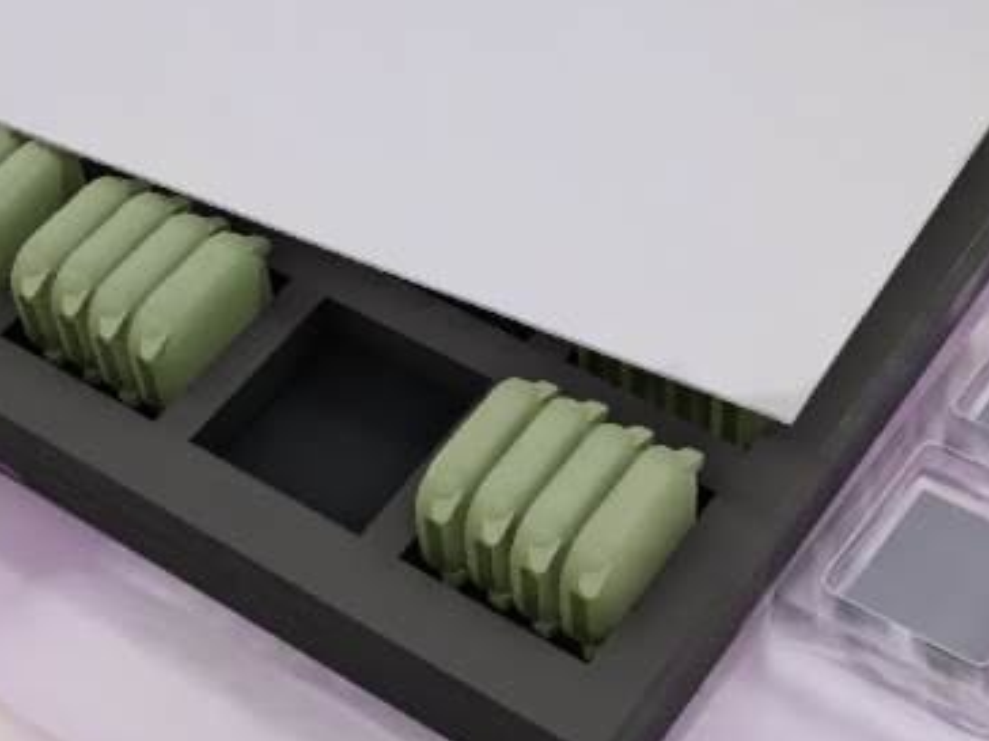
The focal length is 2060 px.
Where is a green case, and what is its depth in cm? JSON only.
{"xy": [194, 335], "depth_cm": 56.2}
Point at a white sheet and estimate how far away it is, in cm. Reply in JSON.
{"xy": [626, 115], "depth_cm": 58.9}
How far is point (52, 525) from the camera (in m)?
0.588
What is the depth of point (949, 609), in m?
0.547
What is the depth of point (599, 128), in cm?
58.6
